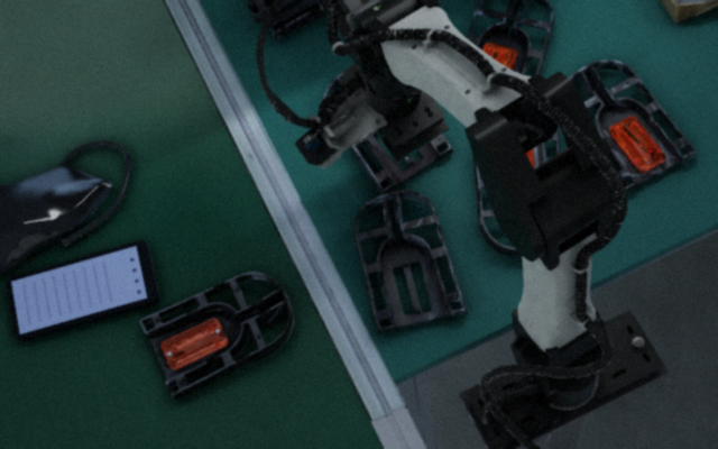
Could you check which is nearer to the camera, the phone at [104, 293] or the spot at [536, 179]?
spot at [536, 179]
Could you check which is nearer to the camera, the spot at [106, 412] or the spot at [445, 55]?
spot at [445, 55]
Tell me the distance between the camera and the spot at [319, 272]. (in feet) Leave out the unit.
4.8
